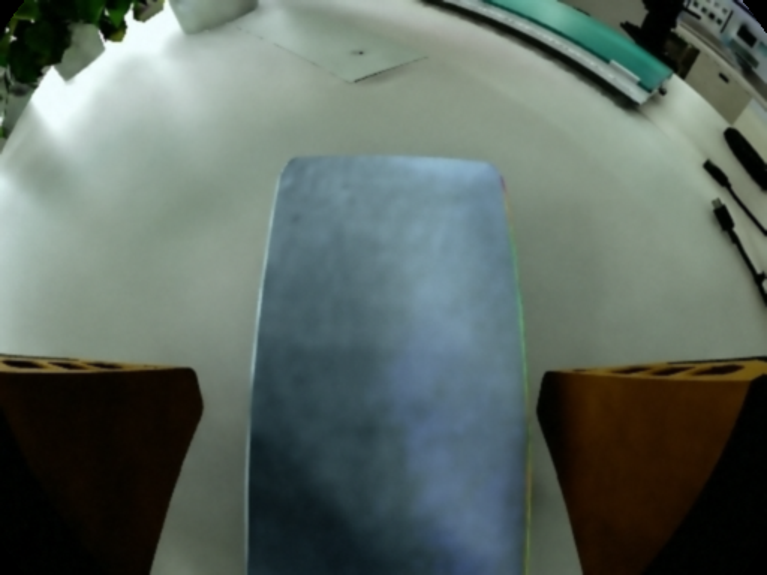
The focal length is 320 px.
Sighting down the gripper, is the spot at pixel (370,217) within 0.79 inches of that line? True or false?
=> false
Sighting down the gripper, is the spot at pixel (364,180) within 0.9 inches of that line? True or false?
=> false
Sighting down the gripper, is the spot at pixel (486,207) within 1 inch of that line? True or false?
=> false
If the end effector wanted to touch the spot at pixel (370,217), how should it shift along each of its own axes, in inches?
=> 0.1 right, then 1.7 up, then 0.3 forward
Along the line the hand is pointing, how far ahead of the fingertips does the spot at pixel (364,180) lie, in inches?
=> 0.5
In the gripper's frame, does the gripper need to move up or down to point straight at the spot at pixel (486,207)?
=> up
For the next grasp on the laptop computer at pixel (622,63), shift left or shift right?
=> right
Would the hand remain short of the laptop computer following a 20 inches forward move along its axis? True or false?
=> false
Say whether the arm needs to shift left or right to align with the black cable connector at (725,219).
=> right
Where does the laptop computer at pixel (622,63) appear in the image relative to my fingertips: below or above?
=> above
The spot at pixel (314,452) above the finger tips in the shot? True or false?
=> false
